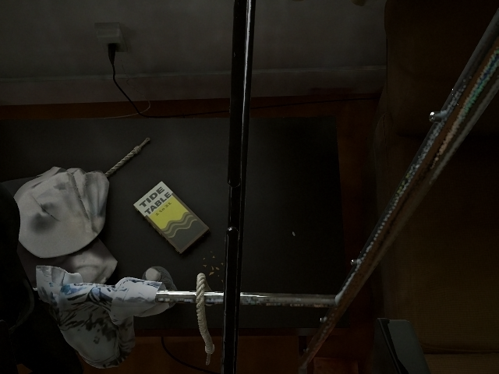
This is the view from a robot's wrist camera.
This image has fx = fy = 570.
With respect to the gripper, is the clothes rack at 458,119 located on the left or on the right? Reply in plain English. In the photo, the clothes rack at 458,119 is found to the right of the gripper.
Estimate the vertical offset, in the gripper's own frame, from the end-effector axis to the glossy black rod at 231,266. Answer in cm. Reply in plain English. The TCP, moving up or down in gripper coordinates to center on the glossy black rod at 231,266, needs to go 6.9 centimeters down.
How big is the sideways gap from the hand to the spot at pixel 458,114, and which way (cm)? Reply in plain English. To line the gripper up with the spot at pixel 458,114, it needs to move 15.4 centimeters to the right.
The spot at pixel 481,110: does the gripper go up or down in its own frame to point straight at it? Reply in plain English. For pointing at the spot at pixel 481,110, the required vertical shift in the end effector's frame is down.
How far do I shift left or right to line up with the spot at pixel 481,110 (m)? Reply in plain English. The side offset from the fingertips to the spot at pixel 481,110 works out to 0.166 meters to the right.
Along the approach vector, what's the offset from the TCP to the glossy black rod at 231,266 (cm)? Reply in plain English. In the gripper's forward direction, the gap from the tips to the glossy black rod at 231,266 measures 12.9 centimeters.
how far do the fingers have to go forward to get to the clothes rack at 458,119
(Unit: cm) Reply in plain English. Looking down the gripper's axis, the fingertips are behind the clothes rack at 458,119 by 25.3 centimeters.
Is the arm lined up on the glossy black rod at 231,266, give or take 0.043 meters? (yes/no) no
